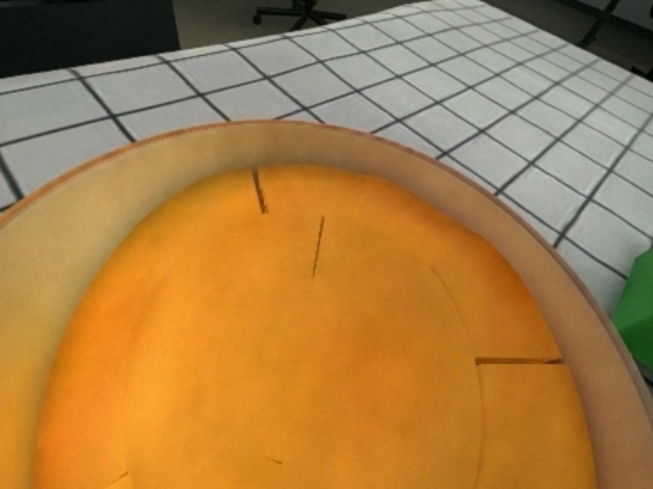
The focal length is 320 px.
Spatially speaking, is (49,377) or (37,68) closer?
(49,377)

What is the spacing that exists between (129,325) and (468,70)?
1.020ft

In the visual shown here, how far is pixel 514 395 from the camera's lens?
0.063 metres

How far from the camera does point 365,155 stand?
0.089 meters

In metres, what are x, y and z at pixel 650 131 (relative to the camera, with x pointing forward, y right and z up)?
(0.263, 0.272, 0.095)

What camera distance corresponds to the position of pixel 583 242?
0.542 ft

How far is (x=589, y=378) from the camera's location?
62 mm

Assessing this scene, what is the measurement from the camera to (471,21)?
1.158ft

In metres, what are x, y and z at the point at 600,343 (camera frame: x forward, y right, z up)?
(0.061, 0.054, -0.019)

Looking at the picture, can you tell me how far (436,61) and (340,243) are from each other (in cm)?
26.4

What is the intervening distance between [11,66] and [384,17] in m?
0.310

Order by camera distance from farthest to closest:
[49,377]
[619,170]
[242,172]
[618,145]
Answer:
[618,145] → [619,170] → [242,172] → [49,377]

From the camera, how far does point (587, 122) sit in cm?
25.1

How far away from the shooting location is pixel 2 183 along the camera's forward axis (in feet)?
0.410

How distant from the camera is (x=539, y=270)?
0.240 feet

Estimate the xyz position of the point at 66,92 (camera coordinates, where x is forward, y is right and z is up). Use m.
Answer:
(0.163, -0.132, 0.078)

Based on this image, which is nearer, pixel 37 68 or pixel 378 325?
pixel 378 325

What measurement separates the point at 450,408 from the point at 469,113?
224mm

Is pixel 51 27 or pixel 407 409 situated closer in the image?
pixel 407 409

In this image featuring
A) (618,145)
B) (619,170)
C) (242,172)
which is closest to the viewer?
(242,172)

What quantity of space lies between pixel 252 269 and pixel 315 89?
17.5 cm

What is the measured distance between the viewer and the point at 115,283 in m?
0.070
